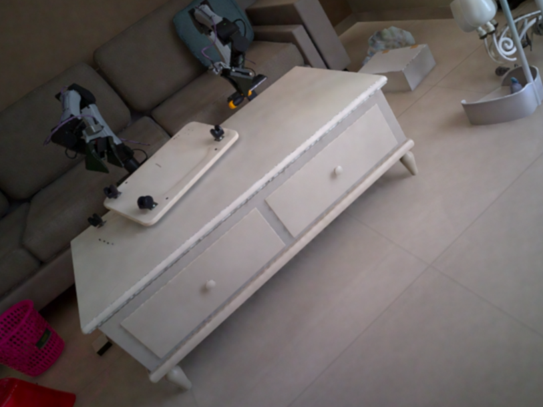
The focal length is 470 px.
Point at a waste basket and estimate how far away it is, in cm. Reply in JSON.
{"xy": [47, 352], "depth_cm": 205.1}
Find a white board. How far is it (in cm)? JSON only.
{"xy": [143, 193], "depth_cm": 169.5}
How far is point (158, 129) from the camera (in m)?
2.509
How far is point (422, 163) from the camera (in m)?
1.873
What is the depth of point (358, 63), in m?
3.068
